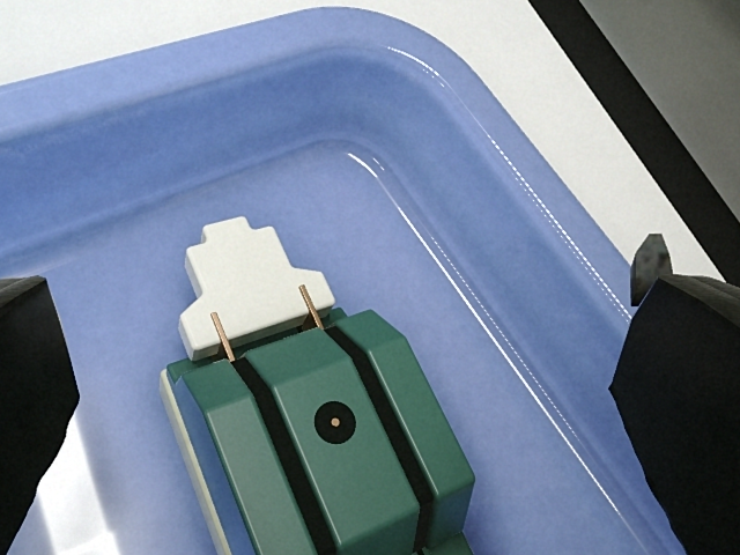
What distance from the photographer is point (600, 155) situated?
233 mm

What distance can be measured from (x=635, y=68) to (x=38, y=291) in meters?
0.24

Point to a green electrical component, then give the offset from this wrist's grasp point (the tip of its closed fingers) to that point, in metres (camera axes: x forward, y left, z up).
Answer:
(319, 463), offset (0.021, 0.008, -0.025)

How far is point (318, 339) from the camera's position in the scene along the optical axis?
124mm

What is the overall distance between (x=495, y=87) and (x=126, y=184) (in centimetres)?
13.8

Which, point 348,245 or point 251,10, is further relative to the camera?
point 251,10

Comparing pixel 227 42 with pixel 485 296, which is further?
pixel 485 296

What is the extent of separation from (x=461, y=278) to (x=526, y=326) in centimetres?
2.3

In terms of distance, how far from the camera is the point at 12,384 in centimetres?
7.2

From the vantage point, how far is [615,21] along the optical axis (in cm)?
25.1

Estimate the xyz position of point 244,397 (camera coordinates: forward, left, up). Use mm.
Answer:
(110, 22, -21)

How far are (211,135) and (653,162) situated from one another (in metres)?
0.20

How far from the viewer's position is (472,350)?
17.7cm

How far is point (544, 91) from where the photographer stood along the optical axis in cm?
23.9

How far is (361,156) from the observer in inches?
7.62

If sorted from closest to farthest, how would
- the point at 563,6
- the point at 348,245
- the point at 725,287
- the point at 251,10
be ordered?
the point at 725,287, the point at 348,245, the point at 251,10, the point at 563,6

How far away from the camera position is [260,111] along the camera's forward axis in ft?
0.55

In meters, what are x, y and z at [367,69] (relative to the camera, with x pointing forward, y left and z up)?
(0.178, 0.001, 0.057)
